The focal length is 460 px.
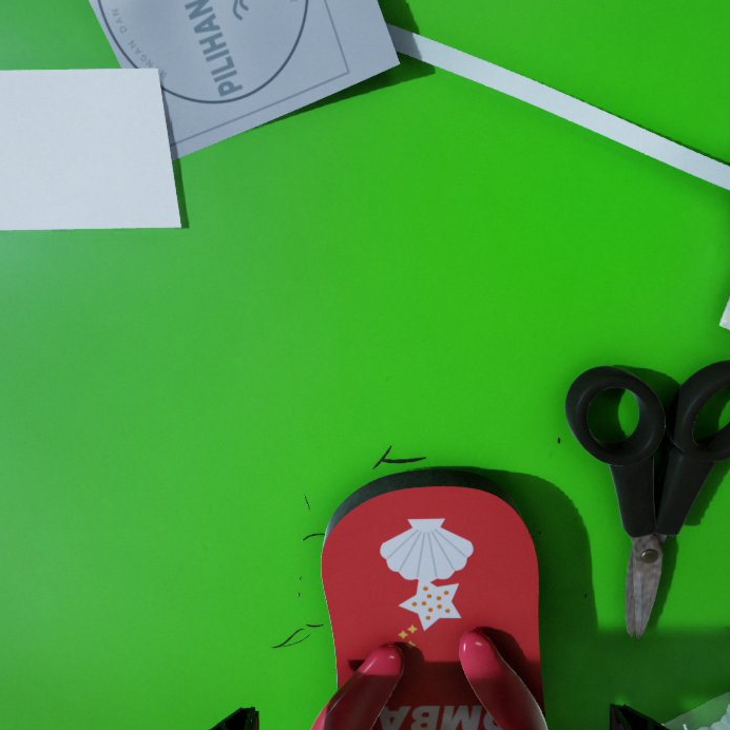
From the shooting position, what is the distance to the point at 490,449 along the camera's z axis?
5.44 inches

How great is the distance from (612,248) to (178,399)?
125 millimetres

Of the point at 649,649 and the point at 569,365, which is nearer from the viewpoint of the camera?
the point at 569,365

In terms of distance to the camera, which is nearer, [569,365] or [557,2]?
[557,2]

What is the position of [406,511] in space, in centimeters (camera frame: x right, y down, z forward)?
(1.2, 4.0, 13.2)

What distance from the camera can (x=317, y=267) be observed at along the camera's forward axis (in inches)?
4.73

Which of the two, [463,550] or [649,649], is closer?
[463,550]

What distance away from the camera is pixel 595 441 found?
0.418 ft

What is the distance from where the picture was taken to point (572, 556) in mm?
151

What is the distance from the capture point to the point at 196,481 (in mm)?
144

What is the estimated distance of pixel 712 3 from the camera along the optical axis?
0.096 m

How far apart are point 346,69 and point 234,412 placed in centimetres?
9.4

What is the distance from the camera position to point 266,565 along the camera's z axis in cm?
15.5

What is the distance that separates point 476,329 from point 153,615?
14.1cm

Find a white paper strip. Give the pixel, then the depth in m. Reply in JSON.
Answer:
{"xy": [107, 165], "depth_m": 0.111}

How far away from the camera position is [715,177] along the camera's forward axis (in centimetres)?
10.4

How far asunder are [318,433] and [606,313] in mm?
87

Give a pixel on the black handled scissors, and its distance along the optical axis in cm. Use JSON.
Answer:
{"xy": [685, 467], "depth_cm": 12.9}

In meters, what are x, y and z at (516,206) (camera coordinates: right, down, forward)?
(0.038, -0.041, 0.113)
